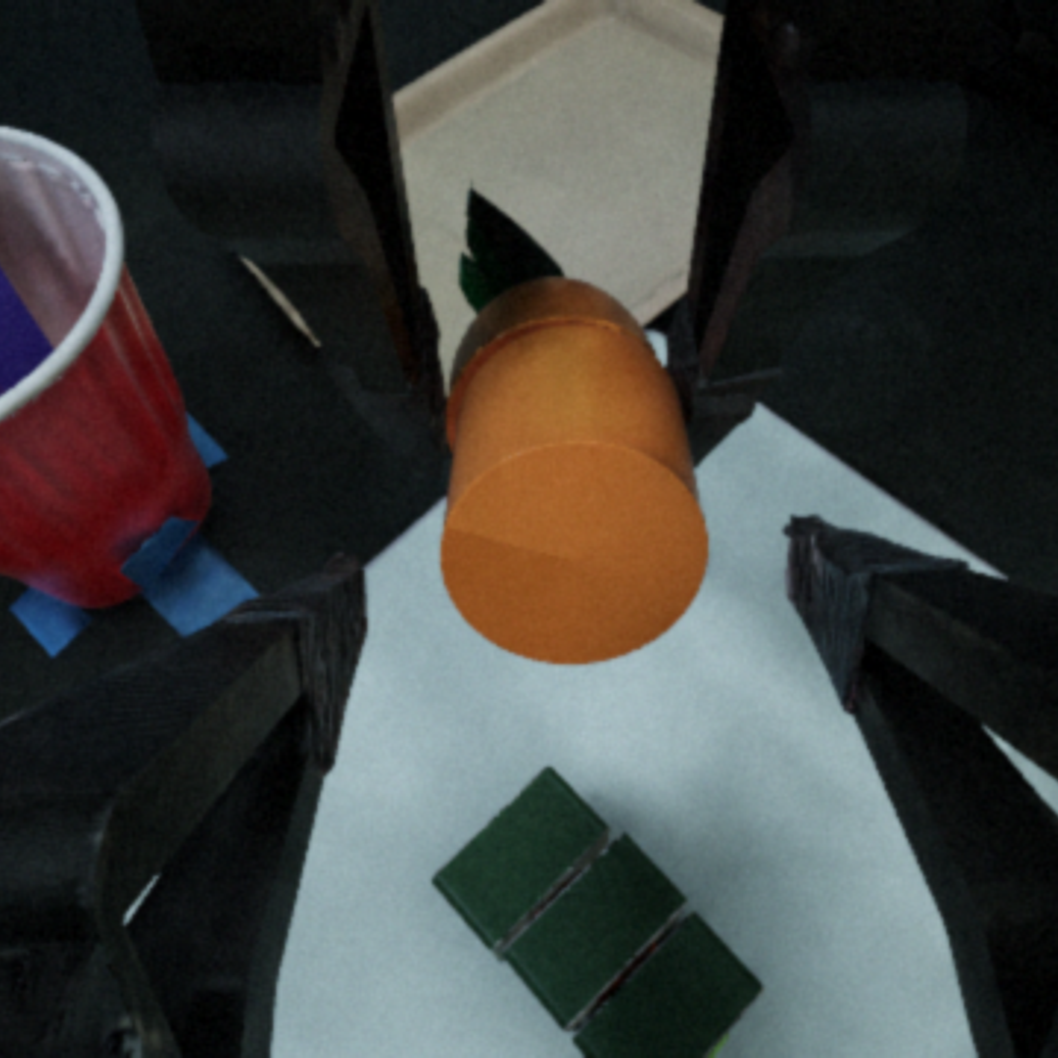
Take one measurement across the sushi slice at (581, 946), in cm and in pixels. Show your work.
Actual span ≈ 3.8 cm
Endpoints: (532, 995), (661, 869)
Apparent span = sqrt((661 - 532)^2 + (995 - 869)^2) = 180 px
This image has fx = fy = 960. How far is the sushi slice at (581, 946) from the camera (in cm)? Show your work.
Depth = focal length * actual span / apparent span = 960 * 3.8 / 180 = 20.3 cm
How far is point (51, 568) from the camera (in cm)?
25.1
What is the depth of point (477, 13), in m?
0.424
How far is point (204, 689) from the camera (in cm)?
9.6
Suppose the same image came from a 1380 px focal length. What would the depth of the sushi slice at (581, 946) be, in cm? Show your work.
Depth = focal length * actual span / apparent span = 1380 * 3.8 / 180 = 29.1 cm
